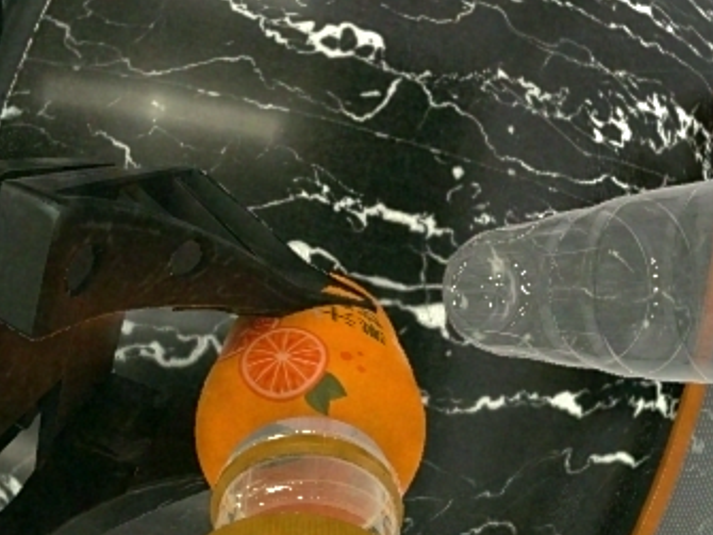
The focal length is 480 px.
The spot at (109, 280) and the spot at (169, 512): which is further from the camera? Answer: spot at (169, 512)
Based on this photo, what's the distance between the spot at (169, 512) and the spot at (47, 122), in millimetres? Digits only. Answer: 215
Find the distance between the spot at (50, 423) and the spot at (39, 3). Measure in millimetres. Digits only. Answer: 258
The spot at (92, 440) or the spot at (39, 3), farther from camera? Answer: spot at (39, 3)
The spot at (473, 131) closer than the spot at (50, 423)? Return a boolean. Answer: False
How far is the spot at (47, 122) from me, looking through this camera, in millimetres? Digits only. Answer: 211
